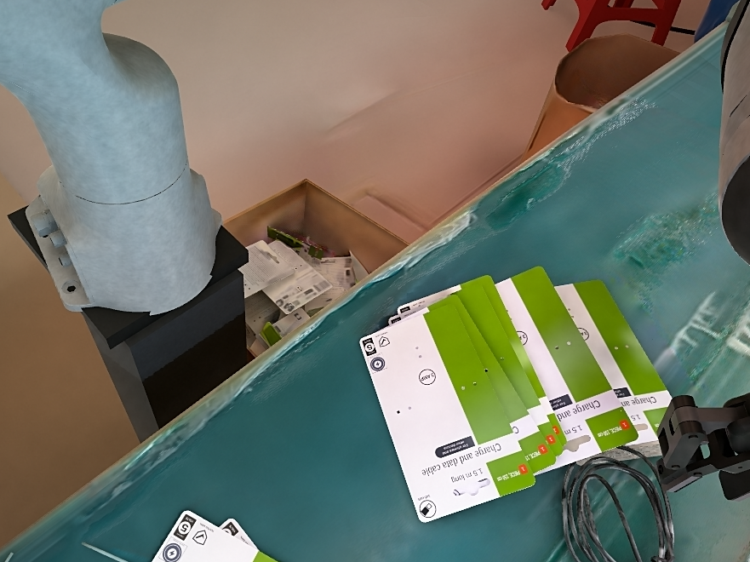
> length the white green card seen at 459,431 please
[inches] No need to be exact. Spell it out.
seven inches
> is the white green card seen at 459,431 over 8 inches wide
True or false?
false
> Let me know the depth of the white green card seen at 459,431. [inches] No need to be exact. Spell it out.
twenty inches
